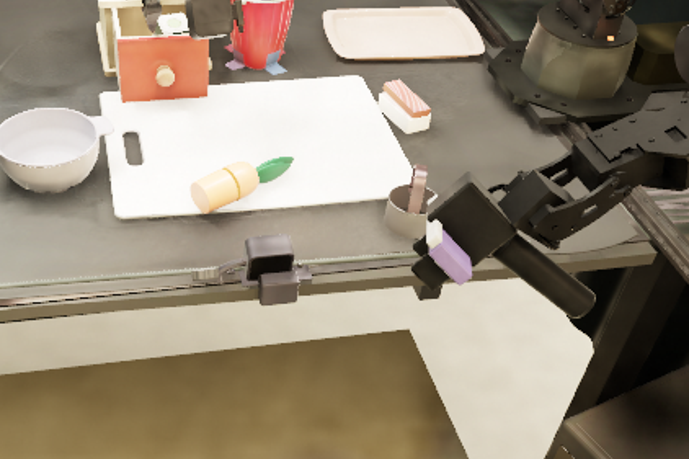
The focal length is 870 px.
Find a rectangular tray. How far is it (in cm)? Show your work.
Pixel: (433, 25)
Opposite edges: (326, 32), (477, 32)
Apparent size = 477 - 326 = 151 px
Actual size ~ 22.4 cm
Depth = focal length * actual size / apparent size = 870 * 22.4 / 151 = 129.1 cm
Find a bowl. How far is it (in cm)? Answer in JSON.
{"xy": [43, 146], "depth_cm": 105.8}
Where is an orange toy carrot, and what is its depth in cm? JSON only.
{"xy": [245, 182], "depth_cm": 97.5}
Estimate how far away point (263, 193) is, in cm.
100.7
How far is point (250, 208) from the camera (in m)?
0.99
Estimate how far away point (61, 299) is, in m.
0.88
